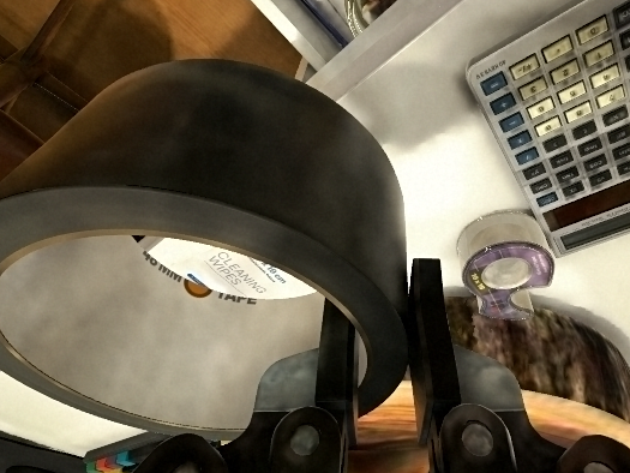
Q: How far is the grey calculator near <539, 85> located from the tape dispenser near <490, 240>? I need it in inches.
A: 3.3 inches
Q: camera to the grey calculator near <539, 85> distance pls
I need it in inches.
A: 6.3 inches
Q: Quick sanity check: the tape dispenser near <490, 240> more than 20 inches out from the camera?
A: no
Q: closer one? the point at <342, 37> / the point at <279, 252>
A: the point at <279, 252>
